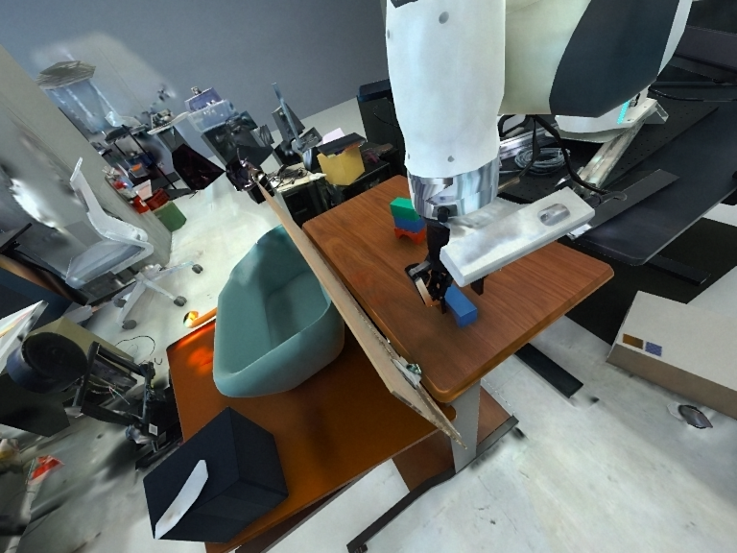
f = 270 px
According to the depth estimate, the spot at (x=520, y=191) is 66.6 centimeters from the camera.
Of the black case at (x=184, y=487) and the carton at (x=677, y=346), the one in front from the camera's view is the black case.
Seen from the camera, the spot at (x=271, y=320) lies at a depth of 71.9 centimeters.
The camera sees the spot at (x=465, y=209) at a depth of 25.5 centimeters.
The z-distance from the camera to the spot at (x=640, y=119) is 67.5 centimeters.
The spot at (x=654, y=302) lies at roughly 97.6 centimeters from the camera.
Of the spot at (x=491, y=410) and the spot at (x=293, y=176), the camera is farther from the spot at (x=293, y=176).
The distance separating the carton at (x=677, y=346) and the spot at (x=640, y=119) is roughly 71.3 centimeters.
